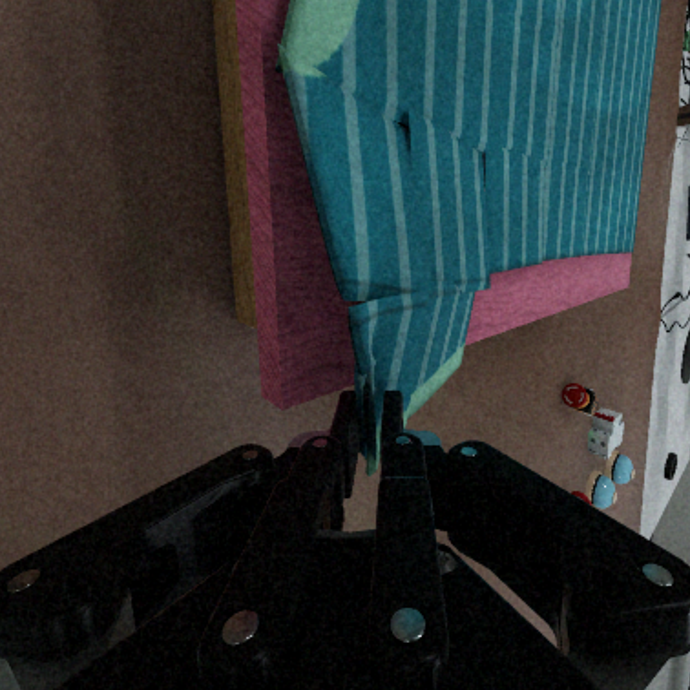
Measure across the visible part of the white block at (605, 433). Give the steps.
Actual span: about 8.6 cm
Edge pixels: (598, 456), (613, 411)
Span in pixels = sqrt((613 - 598)^2 + (456 - 411)^2) = 47 px
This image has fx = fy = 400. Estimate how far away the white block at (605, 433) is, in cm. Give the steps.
Distance = focal length * actual span / span in pixels = 400 * 8.6 / 47 = 73.2 cm
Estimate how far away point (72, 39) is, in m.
0.185
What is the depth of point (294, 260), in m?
0.171
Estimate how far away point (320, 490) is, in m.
0.091
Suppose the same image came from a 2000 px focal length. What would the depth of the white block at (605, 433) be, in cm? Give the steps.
Distance = focal length * actual span / span in pixels = 2000 * 8.6 / 47 = 366.0 cm
